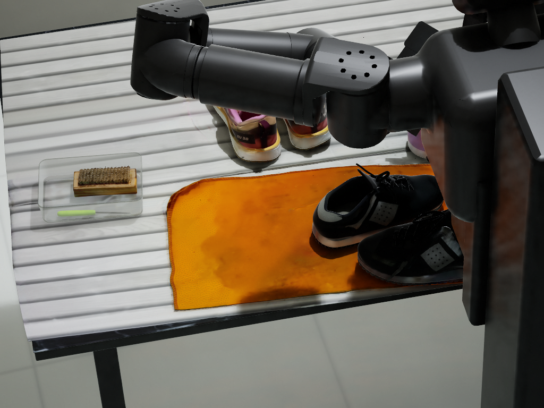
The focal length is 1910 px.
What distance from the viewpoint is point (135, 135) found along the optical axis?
3379mm

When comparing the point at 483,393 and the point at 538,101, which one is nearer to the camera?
the point at 538,101

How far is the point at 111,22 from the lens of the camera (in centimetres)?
361.5

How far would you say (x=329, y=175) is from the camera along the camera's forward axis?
3281 mm

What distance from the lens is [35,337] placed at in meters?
3.05

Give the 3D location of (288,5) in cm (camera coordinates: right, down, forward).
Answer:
(3.1, -37.6, 362.4)

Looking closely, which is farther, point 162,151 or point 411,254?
point 162,151

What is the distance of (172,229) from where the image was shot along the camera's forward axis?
320.3cm

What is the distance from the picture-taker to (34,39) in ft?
11.76

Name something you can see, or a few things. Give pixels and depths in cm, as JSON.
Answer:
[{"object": "wooden brush", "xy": [91, 177], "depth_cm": 325.5}, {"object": "black sneaker", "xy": [429, 261], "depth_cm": 305.9}]

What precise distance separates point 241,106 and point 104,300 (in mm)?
577

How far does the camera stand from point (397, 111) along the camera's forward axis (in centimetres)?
260.8

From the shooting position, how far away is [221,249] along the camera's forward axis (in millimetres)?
3163

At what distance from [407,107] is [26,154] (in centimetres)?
97.1

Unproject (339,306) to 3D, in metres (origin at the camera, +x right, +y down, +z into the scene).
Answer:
(0.109, 0.165, 3.089)

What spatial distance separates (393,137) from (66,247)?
0.61 m

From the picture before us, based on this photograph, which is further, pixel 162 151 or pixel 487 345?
pixel 162 151

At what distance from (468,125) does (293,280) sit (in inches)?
26.18
